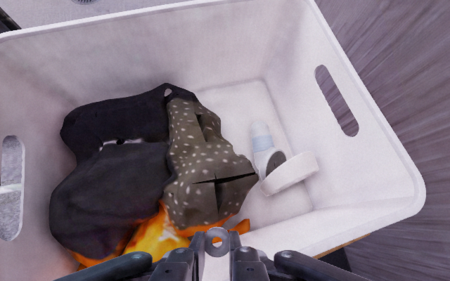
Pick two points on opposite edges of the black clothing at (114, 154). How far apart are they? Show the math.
Real span ~ 22.9 cm
Opposite edges: (80, 262), (134, 95)
Span in the image = sqrt((134 - 80)**2 + (262 - 95)**2) = 176 px
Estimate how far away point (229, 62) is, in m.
0.364
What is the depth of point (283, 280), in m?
0.088
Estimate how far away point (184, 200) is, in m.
0.240
